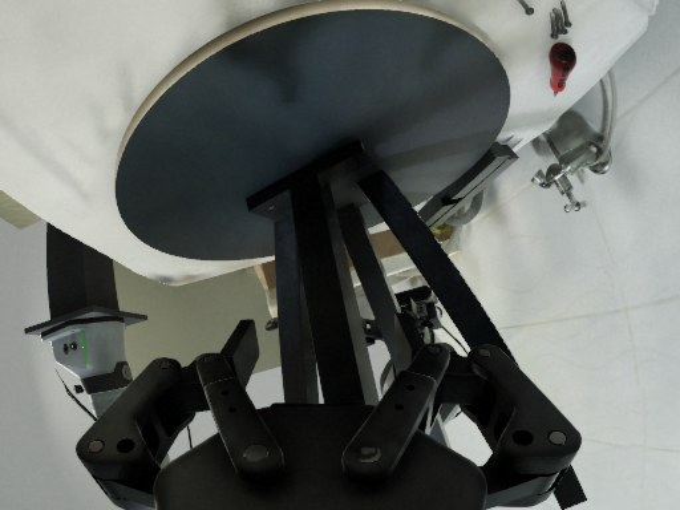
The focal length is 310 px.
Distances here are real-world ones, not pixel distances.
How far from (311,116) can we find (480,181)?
0.32m

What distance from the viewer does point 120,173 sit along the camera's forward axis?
0.18 m

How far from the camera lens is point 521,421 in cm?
6.6

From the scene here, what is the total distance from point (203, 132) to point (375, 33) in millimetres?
124

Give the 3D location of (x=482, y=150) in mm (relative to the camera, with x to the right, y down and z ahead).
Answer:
(182, -133, 352)

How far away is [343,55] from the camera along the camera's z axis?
0.16 metres

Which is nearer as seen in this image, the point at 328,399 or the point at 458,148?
the point at 328,399

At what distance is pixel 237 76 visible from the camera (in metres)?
0.15

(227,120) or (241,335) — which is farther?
(227,120)

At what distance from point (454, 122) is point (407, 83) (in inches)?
3.79

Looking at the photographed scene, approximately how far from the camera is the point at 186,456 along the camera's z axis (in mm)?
63

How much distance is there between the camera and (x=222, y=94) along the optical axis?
0.16m

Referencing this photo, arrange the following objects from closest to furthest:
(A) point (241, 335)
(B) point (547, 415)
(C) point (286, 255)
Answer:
1. (B) point (547, 415)
2. (A) point (241, 335)
3. (C) point (286, 255)

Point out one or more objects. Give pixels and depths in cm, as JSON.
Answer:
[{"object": "black round table", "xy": [203, 153], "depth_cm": 20.1}, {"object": "black cross bar", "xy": [449, 213], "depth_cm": 55.6}, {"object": "red screwdriver", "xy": [565, 59], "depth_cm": 18.0}, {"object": "plumbing fixture", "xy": [593, 150], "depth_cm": 31.6}]

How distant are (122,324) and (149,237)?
419mm

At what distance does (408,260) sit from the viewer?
727mm

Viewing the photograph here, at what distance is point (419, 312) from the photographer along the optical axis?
0.44 meters

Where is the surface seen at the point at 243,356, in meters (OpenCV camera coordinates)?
(-0.043, 0.046, 0.130)
